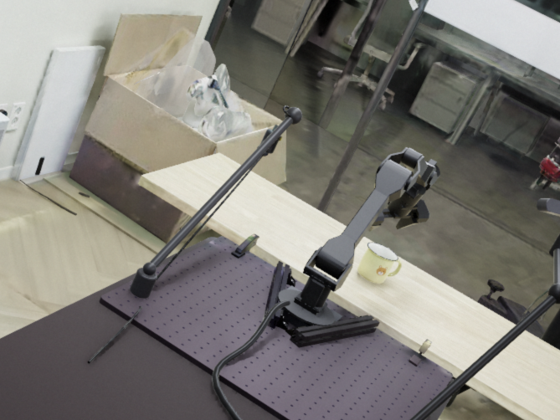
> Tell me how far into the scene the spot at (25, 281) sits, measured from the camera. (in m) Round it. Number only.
3.4
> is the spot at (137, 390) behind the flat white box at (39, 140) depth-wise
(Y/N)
N.
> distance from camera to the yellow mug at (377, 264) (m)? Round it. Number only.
2.8
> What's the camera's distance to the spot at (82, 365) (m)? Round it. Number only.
1.7
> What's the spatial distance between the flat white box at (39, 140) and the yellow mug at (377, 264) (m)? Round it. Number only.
1.9
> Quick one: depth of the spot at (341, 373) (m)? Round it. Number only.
2.1
